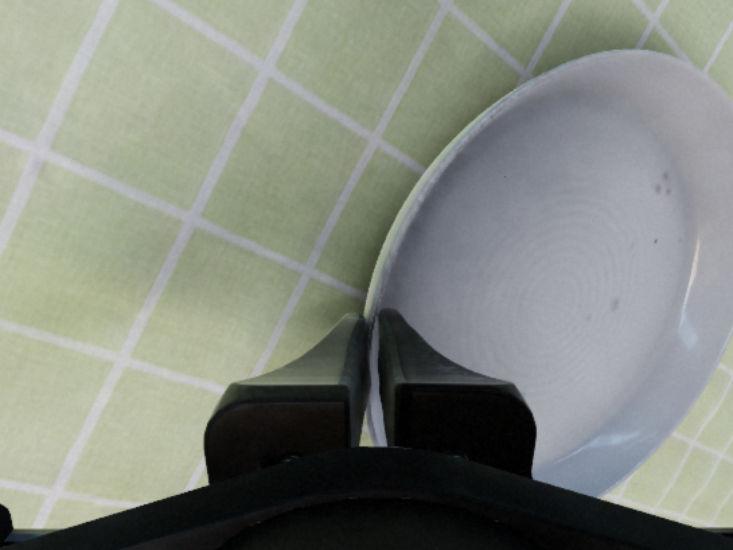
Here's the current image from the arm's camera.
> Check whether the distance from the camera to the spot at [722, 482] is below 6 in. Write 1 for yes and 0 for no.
0
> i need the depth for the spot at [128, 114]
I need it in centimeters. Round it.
13 cm
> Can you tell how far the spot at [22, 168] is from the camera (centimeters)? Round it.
12 cm
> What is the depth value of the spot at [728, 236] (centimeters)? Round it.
21 cm
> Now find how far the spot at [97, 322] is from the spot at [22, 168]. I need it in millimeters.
45 mm
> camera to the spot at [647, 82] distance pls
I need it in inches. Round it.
7 in
